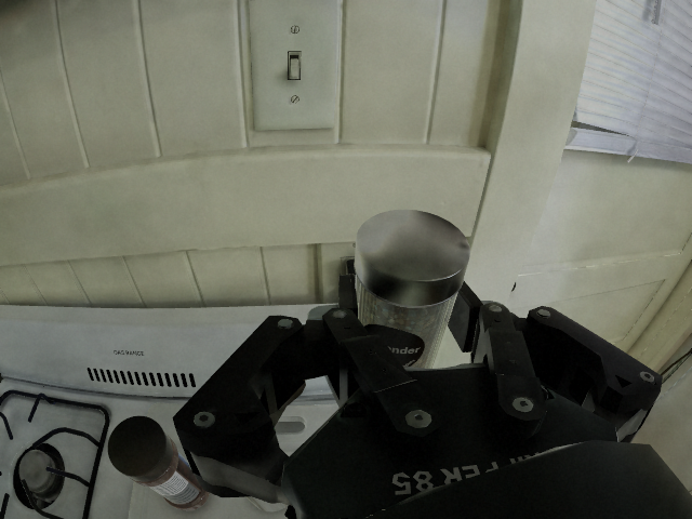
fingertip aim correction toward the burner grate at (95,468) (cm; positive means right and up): -32.3, -26.8
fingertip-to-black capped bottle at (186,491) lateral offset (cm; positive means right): -16.1
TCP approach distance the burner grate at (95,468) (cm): 5.4
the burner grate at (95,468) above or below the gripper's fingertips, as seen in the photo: below
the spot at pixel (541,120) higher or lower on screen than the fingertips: higher
